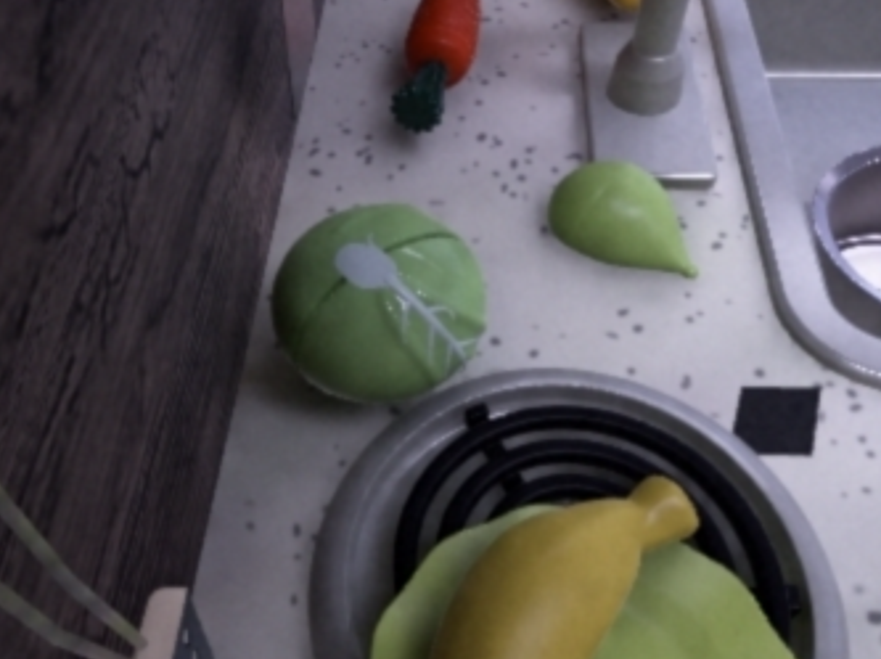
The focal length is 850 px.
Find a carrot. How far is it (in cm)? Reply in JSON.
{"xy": [459, 9], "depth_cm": 35.0}
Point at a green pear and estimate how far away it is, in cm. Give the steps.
Location: (596, 215)
Endpoints: (547, 201), (679, 223)
Span in the image = sqrt((679 - 547)^2 + (223 - 201)^2) = 134 px
Real span: about 4.5 cm
Depth = focal length * real span / span in the image = 850 * 4.5 / 134 = 28.5 cm
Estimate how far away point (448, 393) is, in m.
0.260
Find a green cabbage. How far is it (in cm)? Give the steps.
Location: (403, 300)
Endpoints: (270, 303), (486, 303)
Span in the image = 486 - 270 = 216 px
Real span: about 6.4 cm
Depth = focal length * real span / span in the image = 850 * 6.4 / 216 = 25.2 cm
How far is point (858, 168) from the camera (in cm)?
34.6
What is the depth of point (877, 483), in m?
0.244
